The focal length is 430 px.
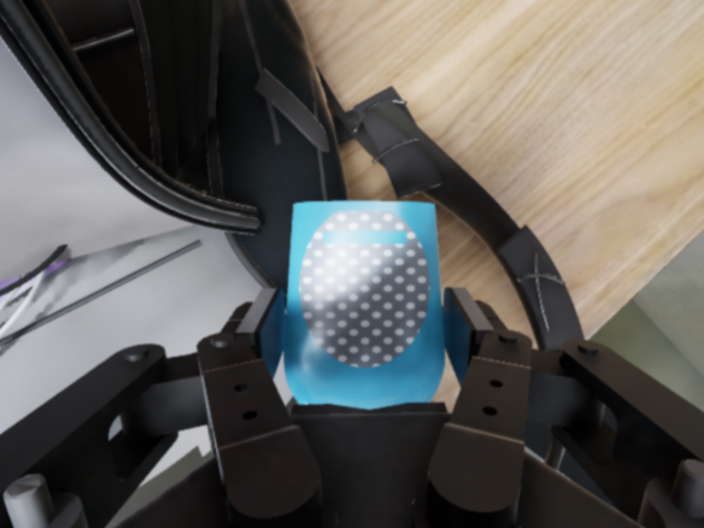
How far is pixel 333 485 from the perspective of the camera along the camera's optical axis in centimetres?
6.6

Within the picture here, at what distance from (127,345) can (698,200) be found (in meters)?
0.393

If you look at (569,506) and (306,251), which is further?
(306,251)

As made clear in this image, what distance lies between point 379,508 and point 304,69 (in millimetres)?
250

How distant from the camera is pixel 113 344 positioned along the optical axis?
0.739 feet

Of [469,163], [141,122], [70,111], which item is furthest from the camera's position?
[469,163]

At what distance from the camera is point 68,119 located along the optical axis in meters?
0.109

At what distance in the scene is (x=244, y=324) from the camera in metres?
0.121

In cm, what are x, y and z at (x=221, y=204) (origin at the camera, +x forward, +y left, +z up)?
(18.9, 5.6, 2.6)

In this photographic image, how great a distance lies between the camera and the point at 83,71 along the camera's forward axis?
11.0cm

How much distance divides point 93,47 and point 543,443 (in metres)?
0.742

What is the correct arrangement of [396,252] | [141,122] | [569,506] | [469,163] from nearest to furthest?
[569,506] < [396,252] < [141,122] < [469,163]

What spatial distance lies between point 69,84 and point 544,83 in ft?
1.039

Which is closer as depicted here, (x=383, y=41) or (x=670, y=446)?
(x=670, y=446)

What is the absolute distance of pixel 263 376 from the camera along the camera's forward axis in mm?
84

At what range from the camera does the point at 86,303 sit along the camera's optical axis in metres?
0.229

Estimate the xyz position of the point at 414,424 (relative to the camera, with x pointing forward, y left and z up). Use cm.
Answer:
(7.9, -1.2, -3.0)

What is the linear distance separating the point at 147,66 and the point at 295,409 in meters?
0.165

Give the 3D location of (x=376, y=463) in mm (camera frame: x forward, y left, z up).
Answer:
(70, -4, -33)

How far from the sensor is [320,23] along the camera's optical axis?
32.7 centimetres

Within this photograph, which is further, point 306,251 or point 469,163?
point 469,163

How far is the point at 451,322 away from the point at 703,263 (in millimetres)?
1011

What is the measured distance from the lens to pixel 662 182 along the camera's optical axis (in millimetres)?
307
